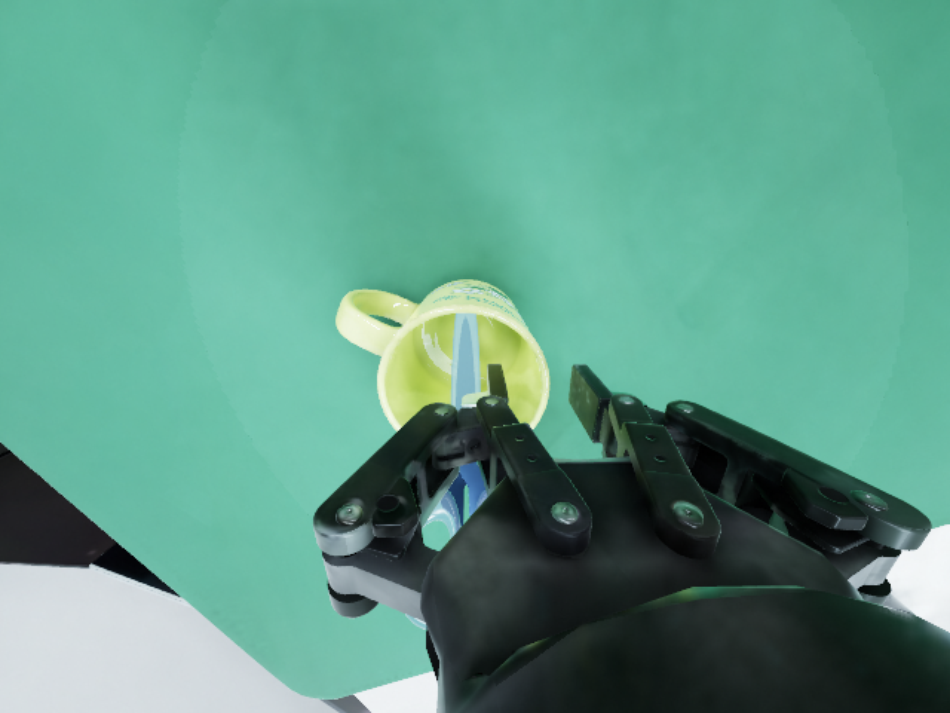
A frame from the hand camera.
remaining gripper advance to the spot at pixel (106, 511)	3.6 in.
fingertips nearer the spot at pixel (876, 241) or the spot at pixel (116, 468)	The spot at pixel (876, 241).
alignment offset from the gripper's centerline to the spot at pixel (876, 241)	Right by 9.8 in / up by 2.5 in.
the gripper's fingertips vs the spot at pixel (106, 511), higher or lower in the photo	Higher.
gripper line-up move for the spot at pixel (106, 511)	Left by 15.1 in / down by 7.1 in.
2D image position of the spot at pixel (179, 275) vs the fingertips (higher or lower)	Higher.
